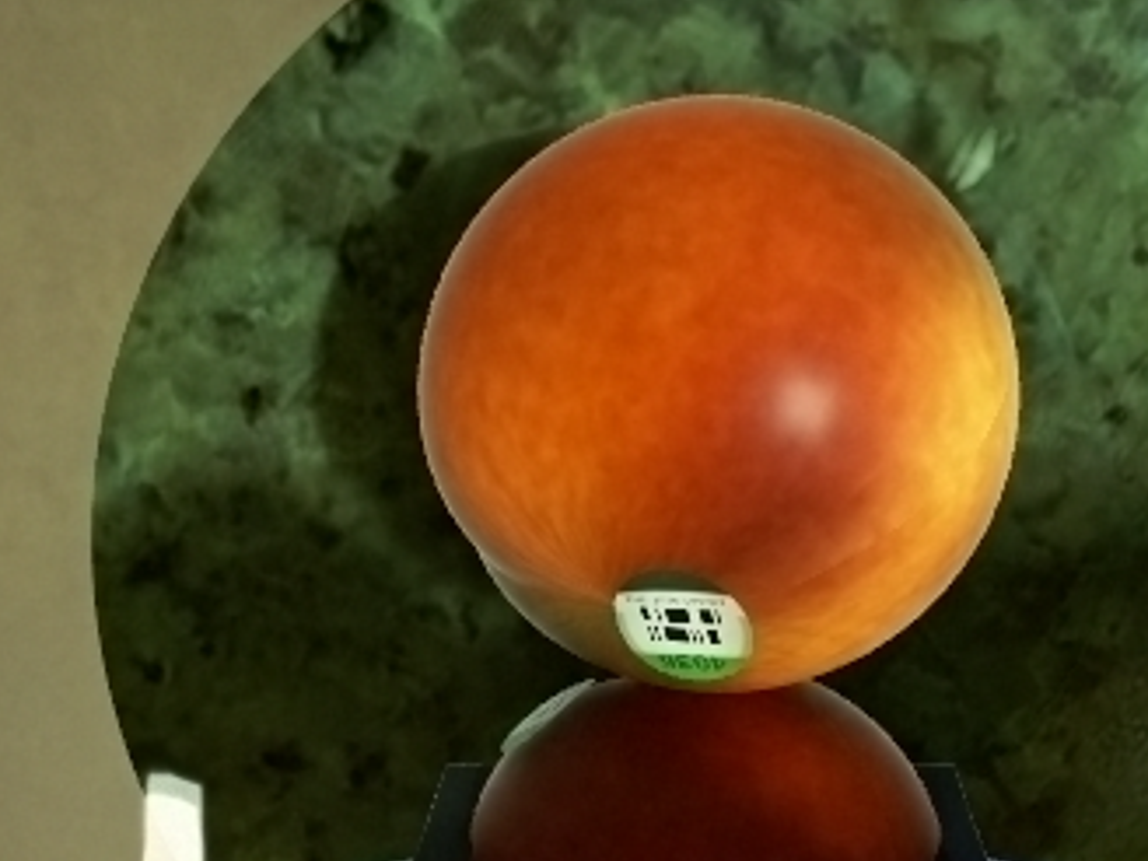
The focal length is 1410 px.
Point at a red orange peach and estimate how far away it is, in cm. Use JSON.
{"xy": [799, 372], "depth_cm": 14.3}
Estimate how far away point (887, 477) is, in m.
0.149
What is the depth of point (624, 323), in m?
0.144
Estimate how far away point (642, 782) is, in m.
0.169
